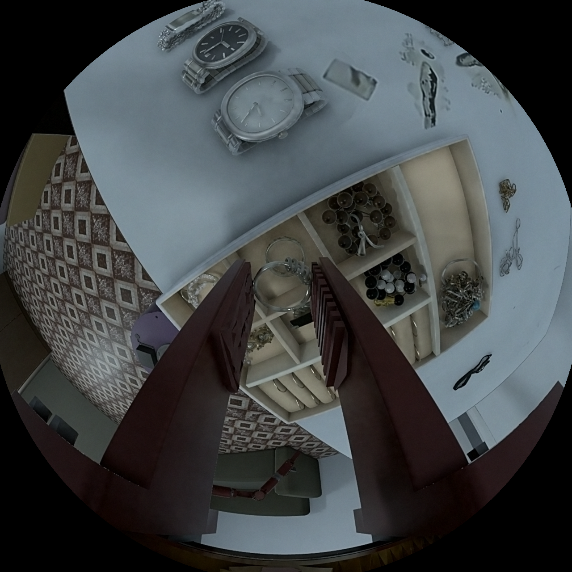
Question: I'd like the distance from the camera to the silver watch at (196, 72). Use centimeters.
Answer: 5.6cm

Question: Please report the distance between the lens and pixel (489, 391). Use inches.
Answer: 9.5in

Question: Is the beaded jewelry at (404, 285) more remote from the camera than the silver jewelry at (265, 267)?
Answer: Yes

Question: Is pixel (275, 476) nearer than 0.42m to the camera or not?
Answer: No

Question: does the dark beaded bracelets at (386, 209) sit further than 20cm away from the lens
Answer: No

